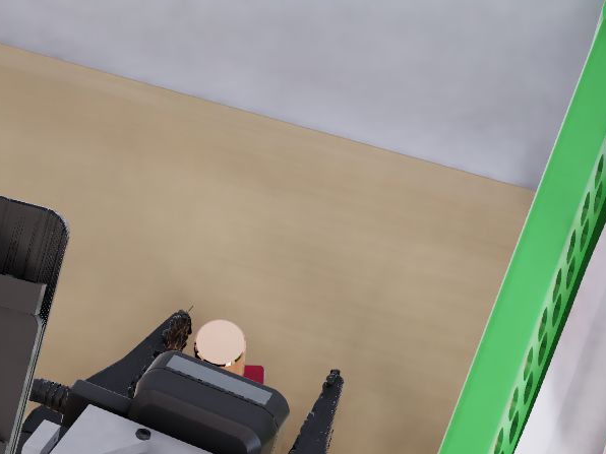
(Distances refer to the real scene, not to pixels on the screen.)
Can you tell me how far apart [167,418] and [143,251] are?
20.5 cm

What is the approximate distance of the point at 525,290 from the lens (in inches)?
32.89

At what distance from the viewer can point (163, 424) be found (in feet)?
2.68

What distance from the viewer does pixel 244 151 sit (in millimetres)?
1034

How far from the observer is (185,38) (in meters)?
1.01

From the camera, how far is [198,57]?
1017 millimetres

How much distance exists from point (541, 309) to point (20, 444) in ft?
0.53

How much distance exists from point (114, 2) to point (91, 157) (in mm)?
61

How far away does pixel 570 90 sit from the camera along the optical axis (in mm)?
967

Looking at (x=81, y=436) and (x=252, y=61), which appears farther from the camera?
(x=252, y=61)

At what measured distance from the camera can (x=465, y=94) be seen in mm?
988

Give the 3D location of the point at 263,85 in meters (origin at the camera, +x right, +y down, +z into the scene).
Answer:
(-0.014, -0.049, 1.022)

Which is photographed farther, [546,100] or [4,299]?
[546,100]

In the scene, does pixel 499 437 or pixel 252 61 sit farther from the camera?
pixel 252 61

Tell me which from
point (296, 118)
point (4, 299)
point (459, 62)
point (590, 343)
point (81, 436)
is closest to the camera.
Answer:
point (4, 299)

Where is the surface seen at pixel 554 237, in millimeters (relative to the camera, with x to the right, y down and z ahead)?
(72, 3, 843)

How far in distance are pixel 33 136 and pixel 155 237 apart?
58 millimetres

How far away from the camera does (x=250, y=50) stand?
100.2cm

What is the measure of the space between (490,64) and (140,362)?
0.513 feet

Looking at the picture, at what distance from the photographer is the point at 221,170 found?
3.379 feet

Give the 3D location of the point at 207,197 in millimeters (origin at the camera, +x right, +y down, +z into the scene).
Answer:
(-33, -10, 1025)

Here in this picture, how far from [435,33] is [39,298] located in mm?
384

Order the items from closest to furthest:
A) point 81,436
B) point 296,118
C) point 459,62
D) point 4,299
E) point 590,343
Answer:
point 4,299
point 81,436
point 590,343
point 459,62
point 296,118
